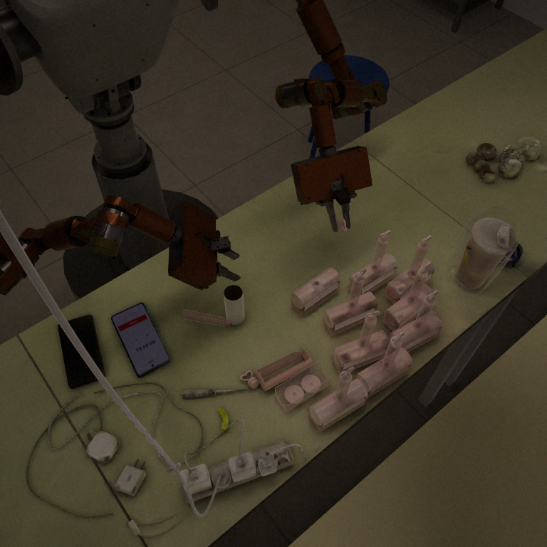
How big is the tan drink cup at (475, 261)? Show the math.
Real size ≈ 22.6 cm
Opposite edges: (457, 294), (507, 208)
Apparent size = √((507 - 457)² + (294 - 208)²) = 99 px
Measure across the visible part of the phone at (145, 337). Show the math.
Real size ≈ 7.8 cm
Opposite edges: (124, 348), (157, 332)
Apparent size = √((157 - 124)² + (348 - 332)²) = 37 px
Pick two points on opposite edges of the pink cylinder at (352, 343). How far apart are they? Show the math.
Real size ≈ 11.7 cm
Opposite edges: (332, 352), (384, 332)
Apparent size = √((384 - 332)² + (352 - 332)²) = 56 px
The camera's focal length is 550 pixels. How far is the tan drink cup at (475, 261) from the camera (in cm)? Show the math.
Depth = focal length · real size / apparent size = 550 · 22.6 / 99 = 125.6 cm
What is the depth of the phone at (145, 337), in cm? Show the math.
Depth = focal length · real size / apparent size = 550 · 7.8 / 37 = 115.9 cm
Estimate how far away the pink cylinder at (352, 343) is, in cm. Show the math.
Depth = focal length · real size / apparent size = 550 · 11.7 / 56 = 114.9 cm
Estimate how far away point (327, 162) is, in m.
1.13
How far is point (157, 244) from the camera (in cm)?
168.4
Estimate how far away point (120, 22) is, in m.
1.01
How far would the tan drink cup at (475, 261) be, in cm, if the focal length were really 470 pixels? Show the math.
Depth = focal length · real size / apparent size = 470 · 22.6 / 99 = 107.3 cm
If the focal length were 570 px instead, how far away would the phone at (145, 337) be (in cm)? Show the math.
Depth = focal length · real size / apparent size = 570 · 7.8 / 37 = 120.2 cm
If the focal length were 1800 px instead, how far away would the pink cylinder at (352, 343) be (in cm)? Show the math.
Depth = focal length · real size / apparent size = 1800 · 11.7 / 56 = 376.1 cm
